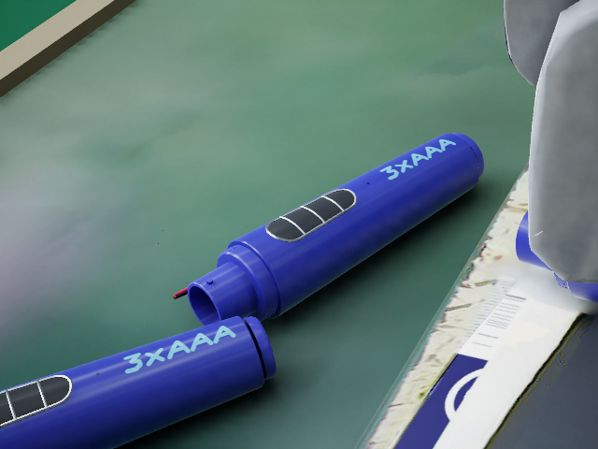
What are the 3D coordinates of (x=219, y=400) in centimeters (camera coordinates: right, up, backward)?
(-3.3, -7.3, -47.8)

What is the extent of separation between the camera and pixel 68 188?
691mm

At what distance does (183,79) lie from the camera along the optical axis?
31.60 inches

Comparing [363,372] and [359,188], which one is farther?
[359,188]

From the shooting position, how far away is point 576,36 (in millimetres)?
252

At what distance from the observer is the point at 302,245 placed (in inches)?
20.65

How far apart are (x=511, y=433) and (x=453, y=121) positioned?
287 mm

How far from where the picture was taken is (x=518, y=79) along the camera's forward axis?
0.71 meters

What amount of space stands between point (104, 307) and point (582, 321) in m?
0.23

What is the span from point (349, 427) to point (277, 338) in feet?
0.24

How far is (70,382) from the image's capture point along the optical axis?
0.46m

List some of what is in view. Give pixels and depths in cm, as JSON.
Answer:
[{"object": "blue casing", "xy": [388, 210], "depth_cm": 55.2}]

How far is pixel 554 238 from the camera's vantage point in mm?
281

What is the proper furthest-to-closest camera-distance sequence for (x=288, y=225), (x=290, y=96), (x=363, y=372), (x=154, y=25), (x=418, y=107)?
(x=154, y=25) > (x=290, y=96) > (x=418, y=107) > (x=288, y=225) > (x=363, y=372)

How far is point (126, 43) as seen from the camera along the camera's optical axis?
2.893 feet

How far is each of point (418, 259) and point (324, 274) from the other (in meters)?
0.05

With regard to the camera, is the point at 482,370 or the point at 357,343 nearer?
the point at 482,370

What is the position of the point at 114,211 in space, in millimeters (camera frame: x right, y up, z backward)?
(-105, 7, -656)
